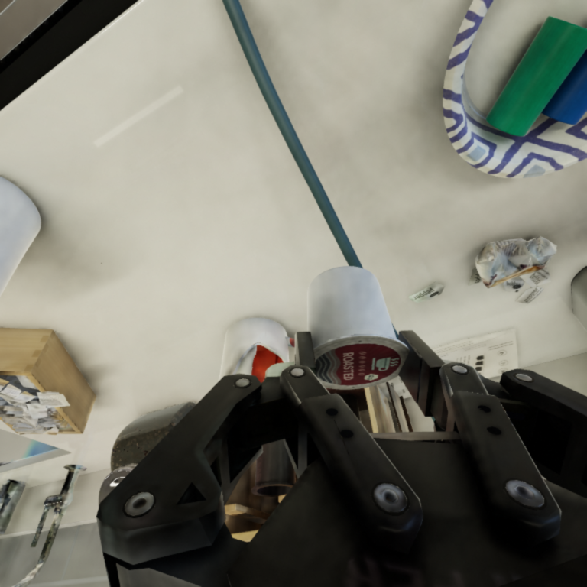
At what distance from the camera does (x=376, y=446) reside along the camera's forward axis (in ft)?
0.254

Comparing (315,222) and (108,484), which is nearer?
(315,222)

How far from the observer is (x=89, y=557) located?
0.713m

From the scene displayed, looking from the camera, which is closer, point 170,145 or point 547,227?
point 170,145

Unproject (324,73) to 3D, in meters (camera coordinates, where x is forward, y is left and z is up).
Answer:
(0.234, -0.021, 0.148)

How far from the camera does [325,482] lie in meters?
0.079

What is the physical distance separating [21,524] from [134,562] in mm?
1111

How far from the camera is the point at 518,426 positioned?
113 millimetres

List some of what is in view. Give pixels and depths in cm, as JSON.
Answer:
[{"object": "sachet", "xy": [433, 291], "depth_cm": 39.2}, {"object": "green block", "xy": [551, 56], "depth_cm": 20.6}, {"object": "crumpled wrapper", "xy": [506, 256], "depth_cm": 34.1}, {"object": "cable", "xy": [240, 28], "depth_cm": 19.2}]

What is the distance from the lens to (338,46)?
0.223 meters

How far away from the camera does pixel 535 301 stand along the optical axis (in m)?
0.418

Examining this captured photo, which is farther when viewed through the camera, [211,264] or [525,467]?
[211,264]

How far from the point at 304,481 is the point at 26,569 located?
107.5 centimetres

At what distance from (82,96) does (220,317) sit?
251 mm

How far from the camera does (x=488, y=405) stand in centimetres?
9.2

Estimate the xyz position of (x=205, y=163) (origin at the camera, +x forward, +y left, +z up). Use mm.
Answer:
(277, 70, 104)

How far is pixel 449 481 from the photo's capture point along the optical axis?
0.076 metres

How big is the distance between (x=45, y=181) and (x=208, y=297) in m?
0.180
